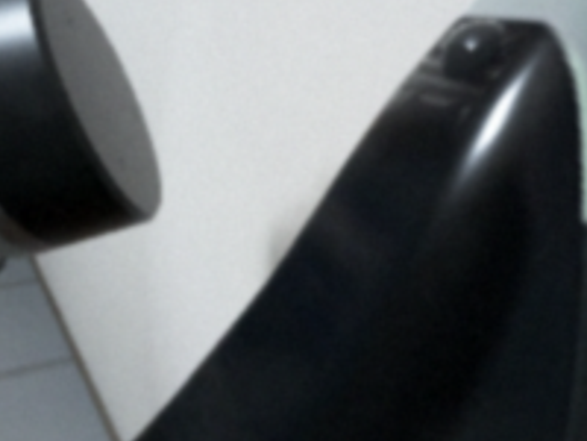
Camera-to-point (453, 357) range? approx. 54 mm
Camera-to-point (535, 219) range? approx. 53 mm
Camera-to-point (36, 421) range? approx. 1570 mm
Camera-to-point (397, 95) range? approx. 73 mm
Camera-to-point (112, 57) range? approx. 207 mm
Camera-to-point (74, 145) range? approx. 153 mm
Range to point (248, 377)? approx. 71 mm
